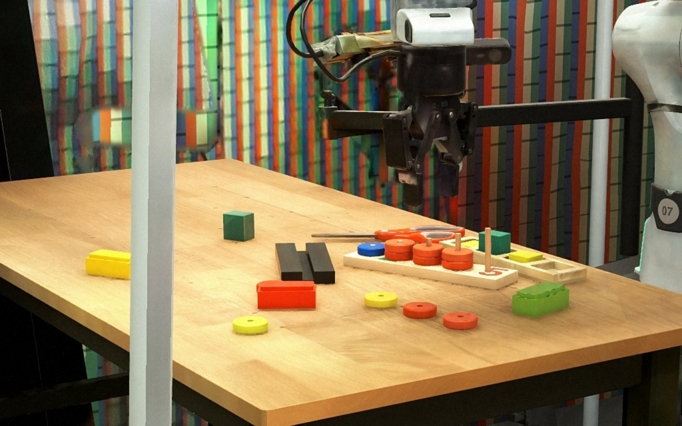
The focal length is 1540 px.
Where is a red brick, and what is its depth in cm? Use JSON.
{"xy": [305, 299], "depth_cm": 167.6}
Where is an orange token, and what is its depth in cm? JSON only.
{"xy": [449, 255], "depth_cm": 178.8}
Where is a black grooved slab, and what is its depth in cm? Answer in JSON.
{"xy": [318, 265], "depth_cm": 180.7}
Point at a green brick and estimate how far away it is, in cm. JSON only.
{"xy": [542, 294], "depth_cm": 164.4}
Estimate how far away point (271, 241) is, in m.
2.007
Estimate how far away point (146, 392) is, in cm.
119.5
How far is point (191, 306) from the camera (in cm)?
169.3
